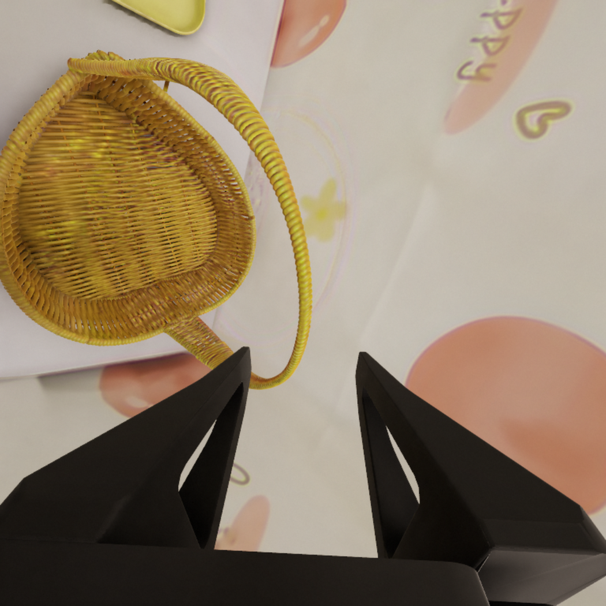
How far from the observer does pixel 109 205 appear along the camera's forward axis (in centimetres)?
29.8

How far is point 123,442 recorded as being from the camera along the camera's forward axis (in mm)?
53

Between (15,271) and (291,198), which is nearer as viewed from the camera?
(291,198)

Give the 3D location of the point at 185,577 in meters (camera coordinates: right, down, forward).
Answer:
(-0.015, 0.035, 0.034)

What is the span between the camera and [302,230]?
14.0cm

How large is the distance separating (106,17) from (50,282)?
257 mm

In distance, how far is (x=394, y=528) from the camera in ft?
0.263

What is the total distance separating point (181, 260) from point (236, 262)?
7.5 centimetres

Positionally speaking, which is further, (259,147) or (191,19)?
(191,19)

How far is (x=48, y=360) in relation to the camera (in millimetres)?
318

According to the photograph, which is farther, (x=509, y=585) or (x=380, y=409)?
(x=380, y=409)

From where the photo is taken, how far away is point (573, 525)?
39 millimetres

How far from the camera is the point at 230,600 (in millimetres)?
33

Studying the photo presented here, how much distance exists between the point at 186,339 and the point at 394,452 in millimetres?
272

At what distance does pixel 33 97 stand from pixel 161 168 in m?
0.109

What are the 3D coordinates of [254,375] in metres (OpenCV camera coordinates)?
(-0.045, 0.067, 0.250)

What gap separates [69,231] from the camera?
0.930 ft
